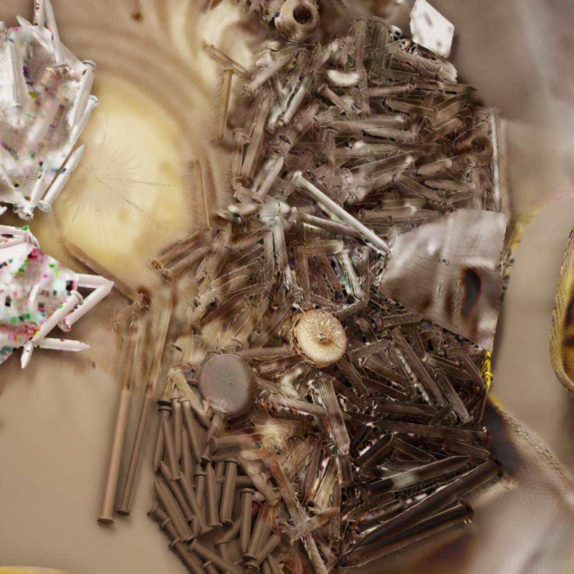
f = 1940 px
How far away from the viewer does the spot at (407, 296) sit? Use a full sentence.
The range from the camera to the spot at (407, 296) is 512 millimeters.
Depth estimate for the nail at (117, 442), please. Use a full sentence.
The distance between the camera and the nail at (117, 442) comes out to 464 millimeters.
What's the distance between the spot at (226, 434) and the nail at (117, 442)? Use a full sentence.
A string stretched from the spot at (226, 434) to the nail at (117, 442) would measure 29 millimeters.
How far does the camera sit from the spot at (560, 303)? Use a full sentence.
The spot at (560, 303) appears at a camera distance of 496 millimeters.
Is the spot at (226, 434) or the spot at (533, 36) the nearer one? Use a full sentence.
Of the spot at (226, 434) and the spot at (533, 36), the camera is closer to the spot at (226, 434).
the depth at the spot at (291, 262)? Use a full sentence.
The z-distance from the camera to the spot at (291, 262) is 505 millimeters.
